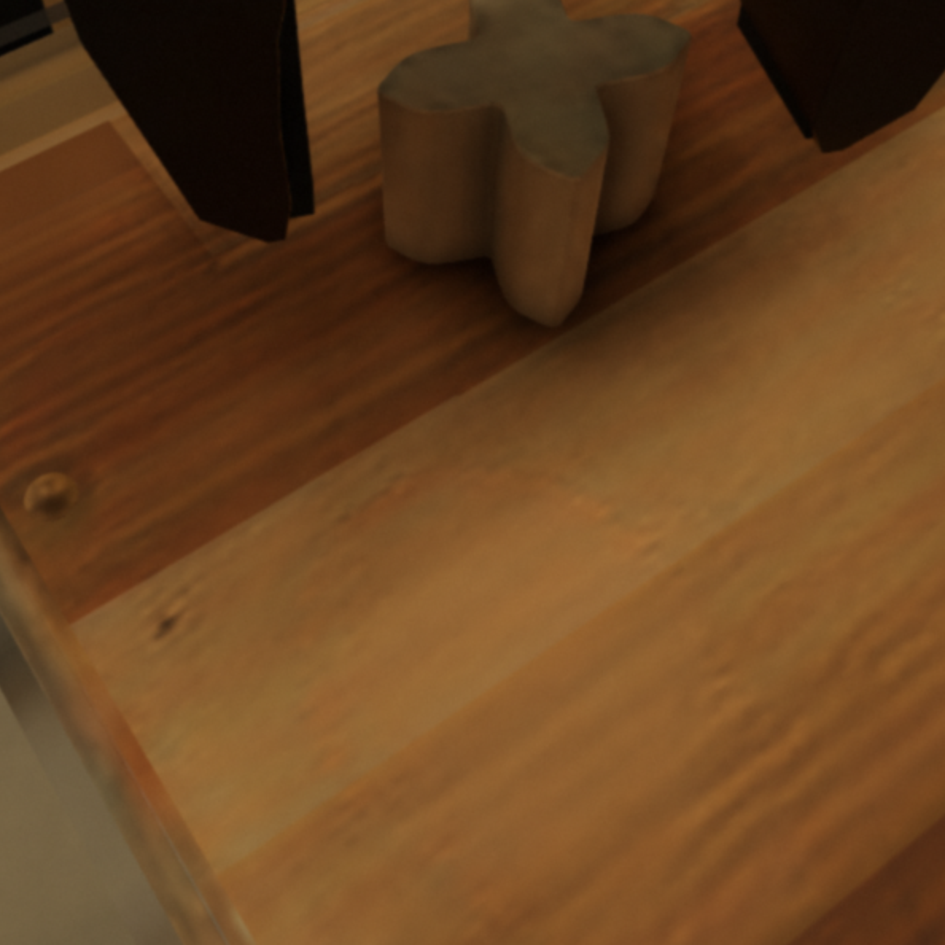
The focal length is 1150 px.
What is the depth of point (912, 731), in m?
0.10
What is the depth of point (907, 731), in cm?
10.4
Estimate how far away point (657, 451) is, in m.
0.12
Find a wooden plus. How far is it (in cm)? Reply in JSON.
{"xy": [562, 171], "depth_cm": 11.0}
